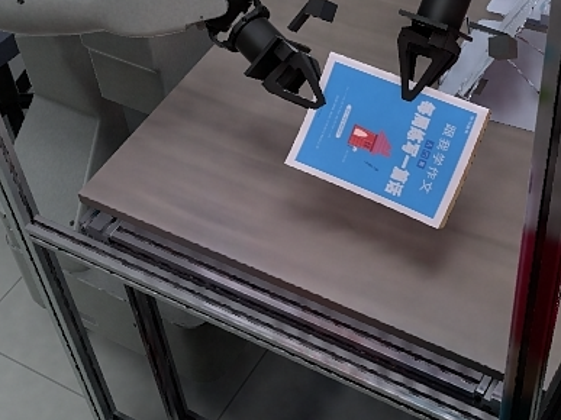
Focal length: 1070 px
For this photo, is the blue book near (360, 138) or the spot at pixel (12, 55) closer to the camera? The blue book near (360, 138) is nearer.
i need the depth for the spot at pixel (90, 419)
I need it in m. I'd say 2.15m.
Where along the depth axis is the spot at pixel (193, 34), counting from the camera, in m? About 1.79m.
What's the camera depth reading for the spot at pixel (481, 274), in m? 1.37m.
